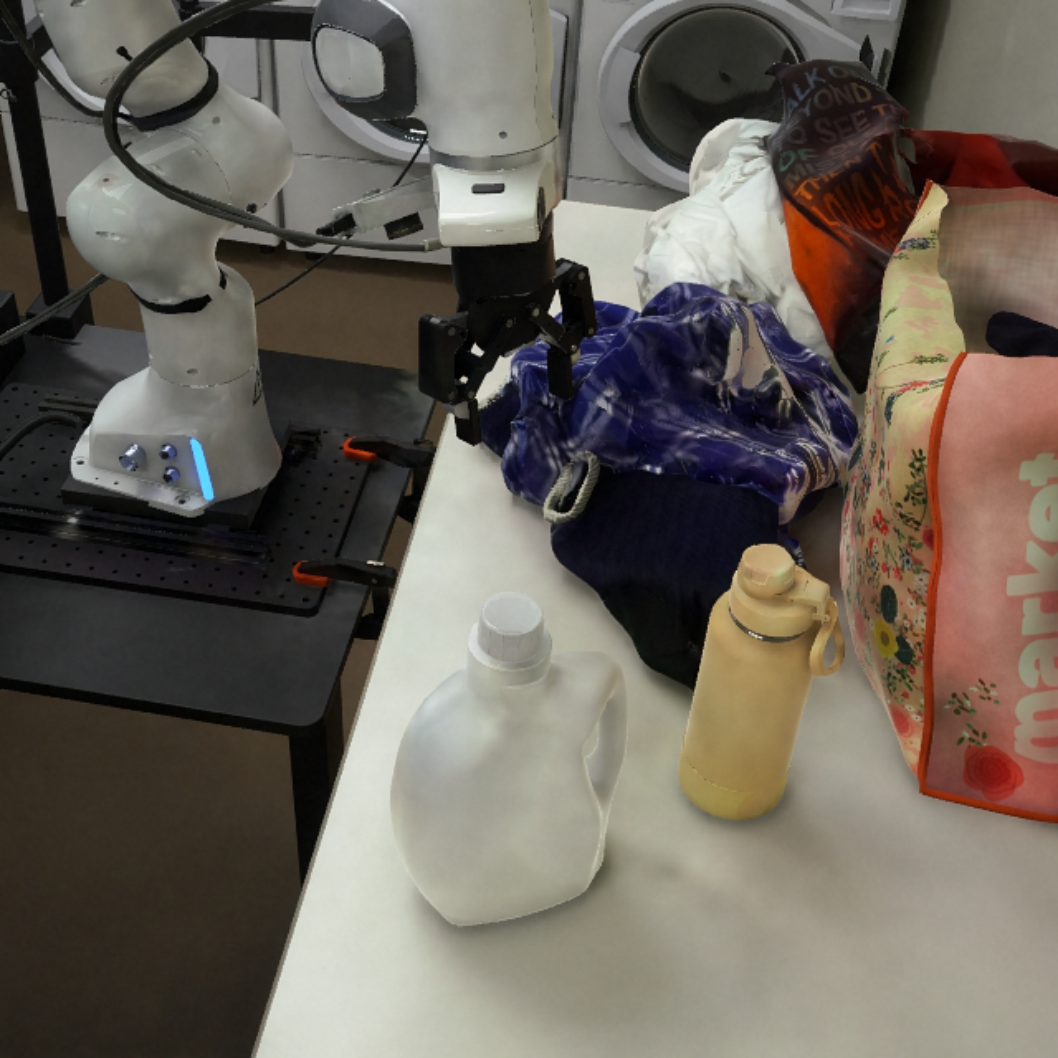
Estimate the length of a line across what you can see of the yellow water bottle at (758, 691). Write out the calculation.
Actual size ≈ 8.9 cm
Endpoints: (697, 678), (806, 702)
Size in the image = √((806 − 697)² + (702 − 678)²) = 112 px
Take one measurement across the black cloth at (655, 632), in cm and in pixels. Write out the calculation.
Actual size ≈ 5.7 cm
Endpoints: (642, 659), (669, 605)
Size in the image = √((669 − 642)² + (659 − 605)²) = 60 px
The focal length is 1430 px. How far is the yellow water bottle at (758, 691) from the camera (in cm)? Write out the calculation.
Depth = focal length × actual size ÷ size in the image = 1430 × 8.9 ÷ 112 = 113.6 cm
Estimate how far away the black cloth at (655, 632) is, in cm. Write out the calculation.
Depth = focal length × actual size ÷ size in the image = 1430 × 5.7 ÷ 60 = 135.8 cm
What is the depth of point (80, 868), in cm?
223.7
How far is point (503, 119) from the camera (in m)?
0.917
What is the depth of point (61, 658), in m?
1.402
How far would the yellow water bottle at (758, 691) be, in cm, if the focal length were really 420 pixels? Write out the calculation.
Depth = focal length × actual size ÷ size in the image = 420 × 8.9 ÷ 112 = 33.4 cm
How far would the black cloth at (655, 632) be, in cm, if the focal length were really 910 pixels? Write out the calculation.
Depth = focal length × actual size ÷ size in the image = 910 × 5.7 ÷ 60 = 86.5 cm
